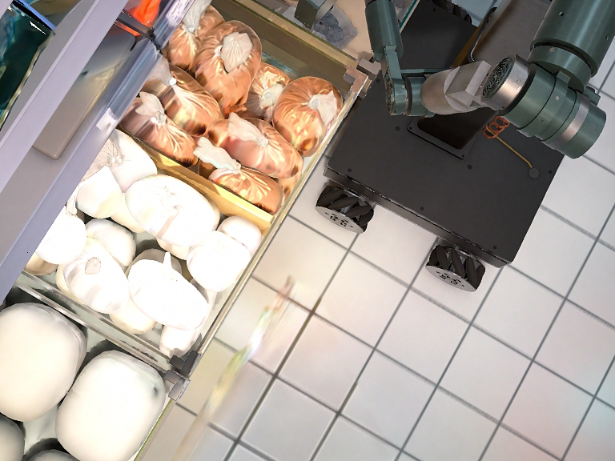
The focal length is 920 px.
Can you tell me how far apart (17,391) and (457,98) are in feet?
3.120

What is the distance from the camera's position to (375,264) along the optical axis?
2.666 meters

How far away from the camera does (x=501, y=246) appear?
2.432 metres

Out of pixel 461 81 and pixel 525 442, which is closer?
pixel 461 81

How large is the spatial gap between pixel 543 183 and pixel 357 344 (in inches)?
27.05

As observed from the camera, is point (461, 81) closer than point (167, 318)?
Yes

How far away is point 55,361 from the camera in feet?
5.526

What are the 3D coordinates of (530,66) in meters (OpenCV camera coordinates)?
(0.288, -0.213, 1.184)

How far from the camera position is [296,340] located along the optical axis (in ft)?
8.571

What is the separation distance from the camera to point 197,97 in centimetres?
180.0

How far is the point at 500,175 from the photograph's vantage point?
96.96 inches

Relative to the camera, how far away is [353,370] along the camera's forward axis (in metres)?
2.612

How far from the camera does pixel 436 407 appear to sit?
2614 millimetres

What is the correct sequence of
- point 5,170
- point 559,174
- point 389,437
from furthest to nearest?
point 559,174 > point 389,437 > point 5,170

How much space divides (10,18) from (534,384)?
6.392 feet

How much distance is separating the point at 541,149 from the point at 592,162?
0.367 metres

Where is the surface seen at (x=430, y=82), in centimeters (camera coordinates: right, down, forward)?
(18.8, -22.7, 139.9)
